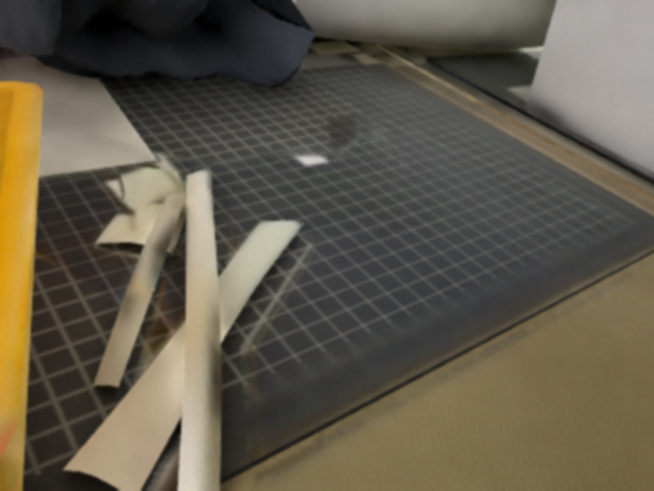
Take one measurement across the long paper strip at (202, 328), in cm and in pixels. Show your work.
Real size ≈ 1.1 cm
Endpoints: (186, 328), (221, 329)
Apparent size = sqrt((221 - 186)^2 + (329 - 328)^2) = 35 px
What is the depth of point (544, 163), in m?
0.36
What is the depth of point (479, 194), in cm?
31.6
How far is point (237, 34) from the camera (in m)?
0.37
